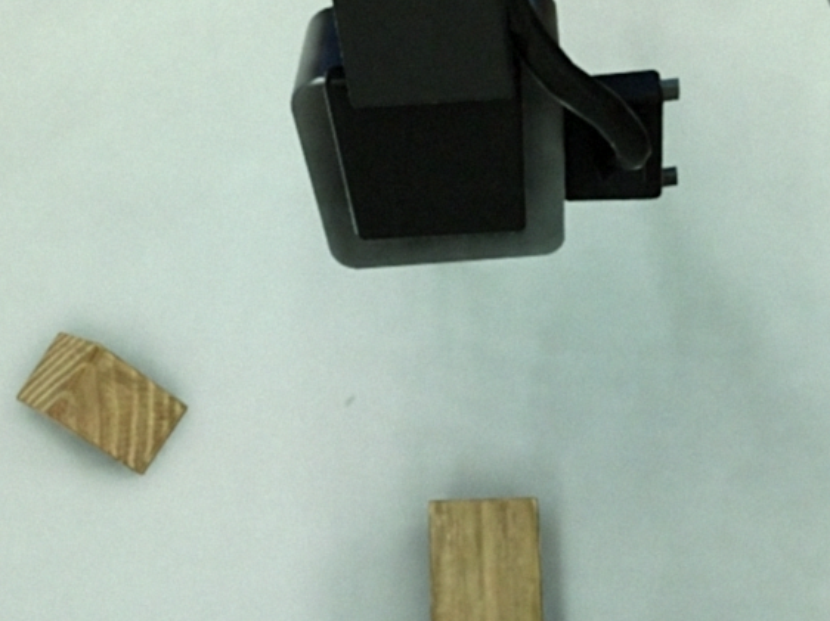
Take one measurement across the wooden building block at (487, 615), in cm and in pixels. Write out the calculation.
Real size ≈ 2.9 cm
Edges: (431, 618), (543, 614)
Size in pixels = √((543 - 431)² + (618 - 614)²) = 112 px
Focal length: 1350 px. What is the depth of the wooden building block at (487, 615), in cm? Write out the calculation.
Distance from the camera = focal length · real size / size in pixels = 1350 · 2.9 / 112 = 35.0 cm
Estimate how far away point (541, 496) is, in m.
0.385
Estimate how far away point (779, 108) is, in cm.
41.1
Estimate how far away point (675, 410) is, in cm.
38.9
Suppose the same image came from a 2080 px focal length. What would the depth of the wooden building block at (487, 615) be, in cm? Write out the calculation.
Distance from the camera = focal length · real size / size in pixels = 2080 · 2.9 / 112 = 53.9 cm
